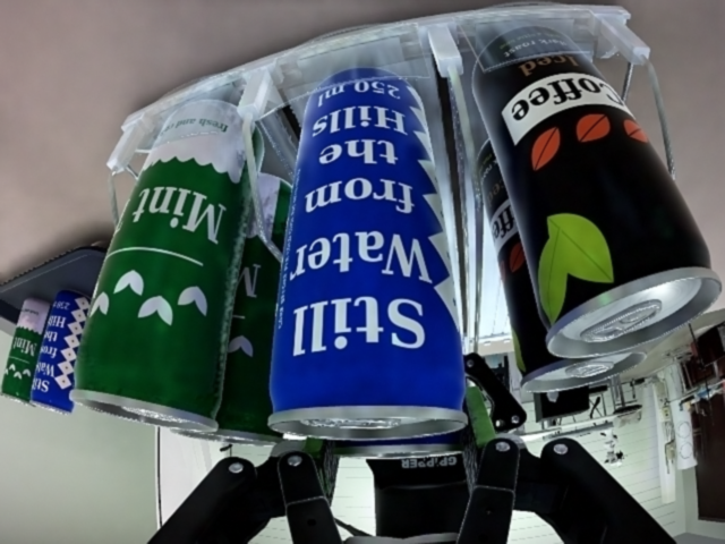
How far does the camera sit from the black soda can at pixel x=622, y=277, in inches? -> Approximately 2.6 in.
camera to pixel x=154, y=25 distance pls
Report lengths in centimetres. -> Somewhere near 12.3 cm.
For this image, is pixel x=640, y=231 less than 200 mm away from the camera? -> Yes.
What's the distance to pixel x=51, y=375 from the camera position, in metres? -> 0.283 m or so.
